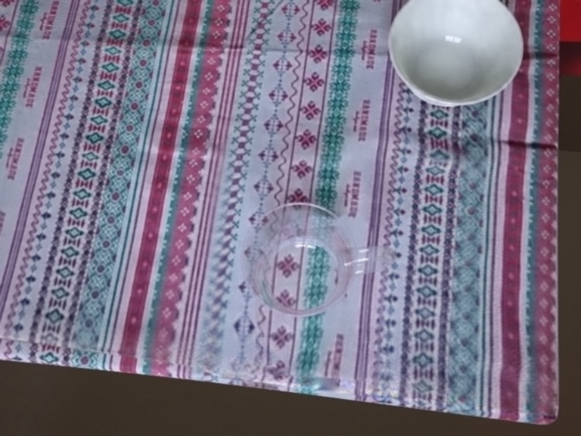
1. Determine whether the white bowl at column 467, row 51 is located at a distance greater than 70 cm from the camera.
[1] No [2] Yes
[1] No
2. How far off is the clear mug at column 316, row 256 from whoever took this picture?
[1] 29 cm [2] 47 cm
[2] 47 cm
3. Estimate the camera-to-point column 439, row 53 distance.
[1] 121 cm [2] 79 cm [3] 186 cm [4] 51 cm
[4] 51 cm
